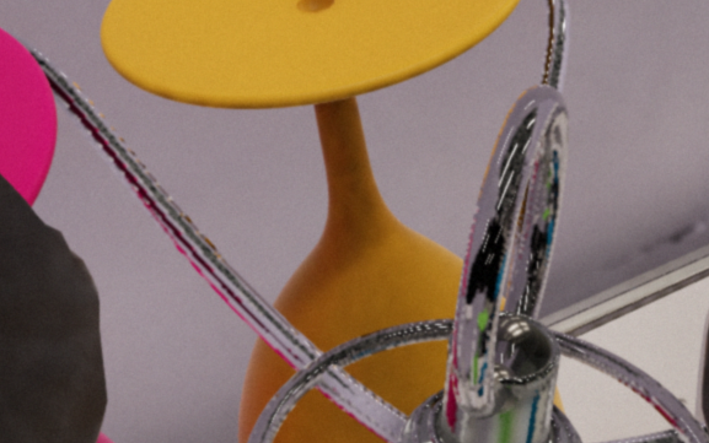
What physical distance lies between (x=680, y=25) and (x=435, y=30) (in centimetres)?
50.8

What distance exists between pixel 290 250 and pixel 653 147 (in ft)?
0.865

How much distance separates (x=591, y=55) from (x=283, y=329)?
495 millimetres

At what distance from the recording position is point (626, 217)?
71.4 centimetres

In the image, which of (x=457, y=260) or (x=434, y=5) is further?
(x=457, y=260)

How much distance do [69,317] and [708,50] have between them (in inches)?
25.48

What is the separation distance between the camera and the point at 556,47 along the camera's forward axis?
19.2cm

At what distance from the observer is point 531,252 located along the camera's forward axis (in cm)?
12.8

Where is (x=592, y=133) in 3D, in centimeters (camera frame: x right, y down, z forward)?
(13.8, -5.1, 65.1)

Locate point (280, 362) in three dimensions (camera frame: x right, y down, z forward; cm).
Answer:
(-1.5, 3.0, 23.8)

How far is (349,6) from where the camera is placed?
197 mm

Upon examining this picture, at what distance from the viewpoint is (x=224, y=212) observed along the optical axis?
1.699 feet

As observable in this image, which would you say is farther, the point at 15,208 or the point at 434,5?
the point at 434,5

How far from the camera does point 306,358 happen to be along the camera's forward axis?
150mm

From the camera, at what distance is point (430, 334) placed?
6.10 inches

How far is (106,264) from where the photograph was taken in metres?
0.494
